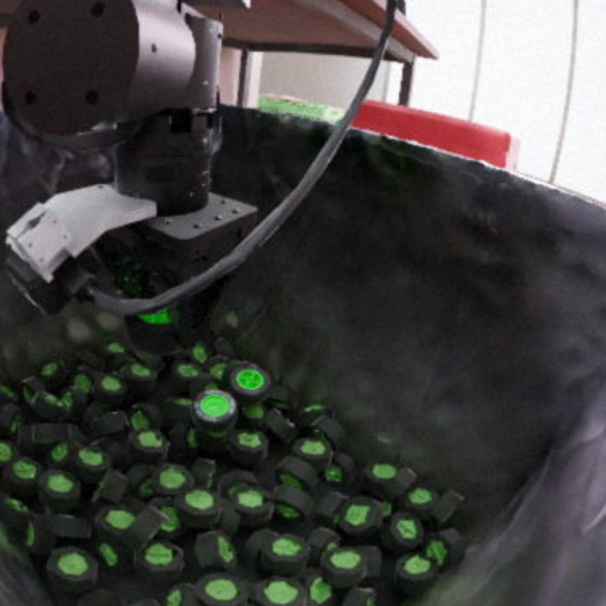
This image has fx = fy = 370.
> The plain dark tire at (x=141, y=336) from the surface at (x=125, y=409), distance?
~327 mm
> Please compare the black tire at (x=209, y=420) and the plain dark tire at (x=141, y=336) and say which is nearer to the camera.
The plain dark tire
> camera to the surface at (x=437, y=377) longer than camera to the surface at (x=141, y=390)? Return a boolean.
False
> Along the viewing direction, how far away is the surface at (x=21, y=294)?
~396 mm
